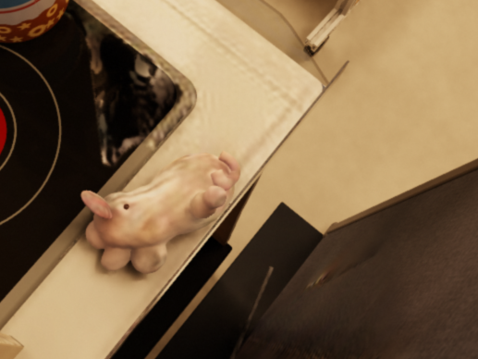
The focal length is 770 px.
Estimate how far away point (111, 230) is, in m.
0.37
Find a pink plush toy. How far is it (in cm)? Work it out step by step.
Location: (175, 193)
Opposite edges: (88, 242), (233, 191)
Size in the image = √((233 − 88)² + (242 − 191)²) = 154 px
Real size ≈ 7.5 cm
Depth = focal length × real size / size in the image = 770 × 7.5 / 154 = 37.5 cm
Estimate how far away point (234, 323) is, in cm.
103.1
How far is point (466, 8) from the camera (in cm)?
119.9
